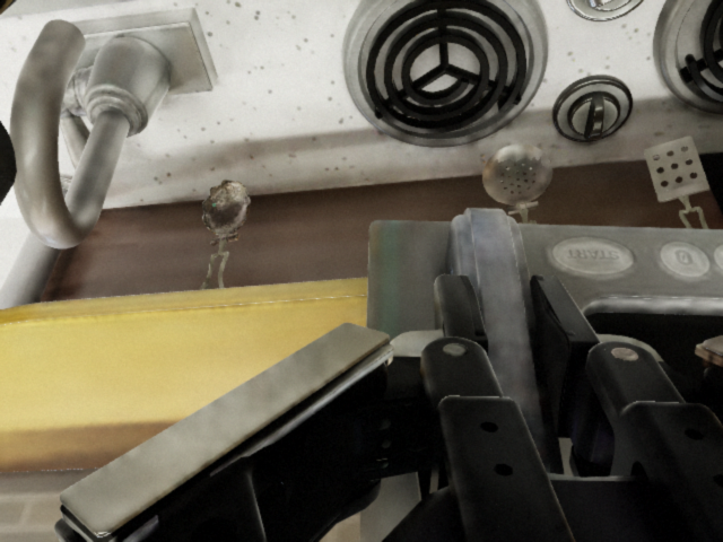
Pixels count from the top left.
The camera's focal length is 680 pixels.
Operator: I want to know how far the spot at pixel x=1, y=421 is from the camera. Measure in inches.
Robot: Roughly 13.3 inches from the viewpoint.
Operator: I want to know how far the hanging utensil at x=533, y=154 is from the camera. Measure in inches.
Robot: Roughly 17.2 inches from the viewpoint.
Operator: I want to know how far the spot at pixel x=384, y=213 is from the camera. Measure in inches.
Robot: Roughly 20.3 inches from the viewpoint.
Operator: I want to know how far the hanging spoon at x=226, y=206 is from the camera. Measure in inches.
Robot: Roughly 18.4 inches from the viewpoint.
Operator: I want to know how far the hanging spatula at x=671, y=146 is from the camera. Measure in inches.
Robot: Roughly 16.7 inches from the viewpoint.
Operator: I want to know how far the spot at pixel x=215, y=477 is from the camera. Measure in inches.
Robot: Roughly 3.5 inches from the viewpoint.
